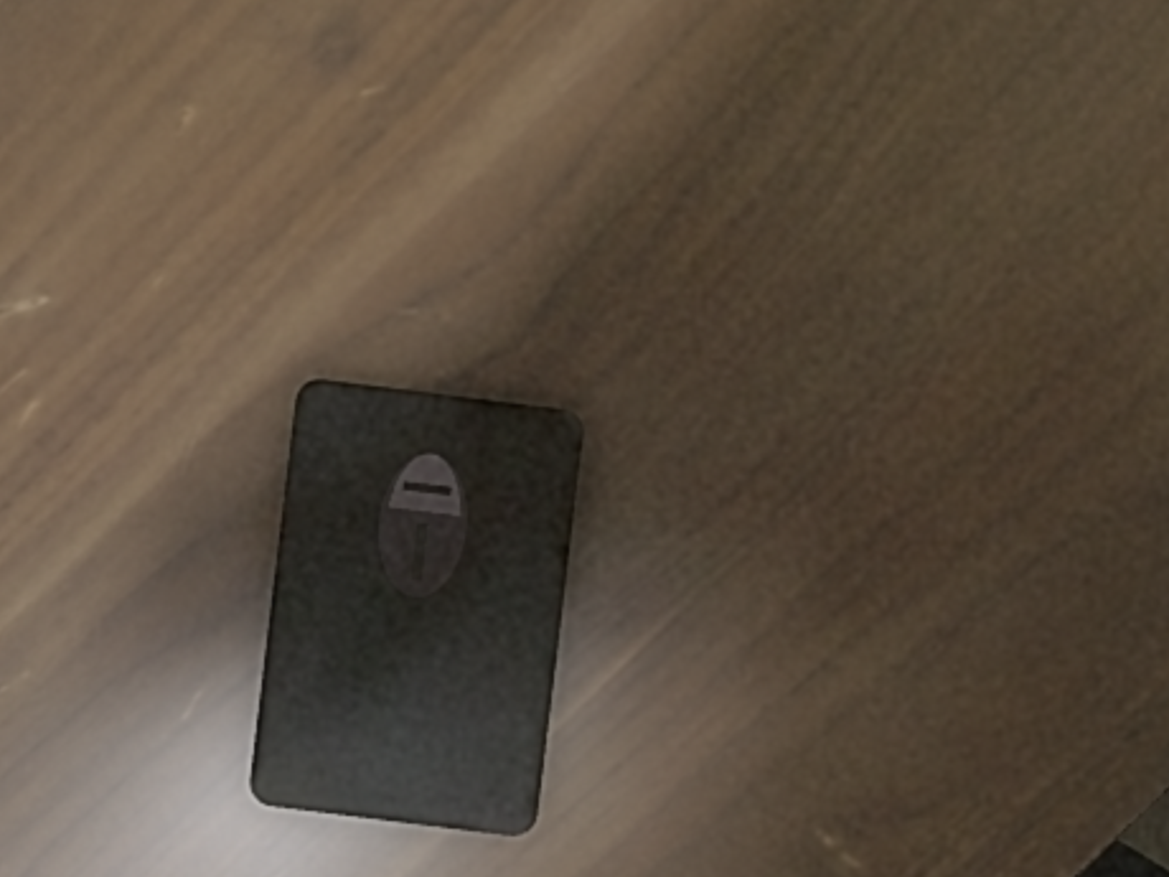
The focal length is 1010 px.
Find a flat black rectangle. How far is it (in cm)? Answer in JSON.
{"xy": [420, 524], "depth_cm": 23.1}
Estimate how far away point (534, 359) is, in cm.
23.5
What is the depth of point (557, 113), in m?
0.235
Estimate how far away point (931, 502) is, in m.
0.235
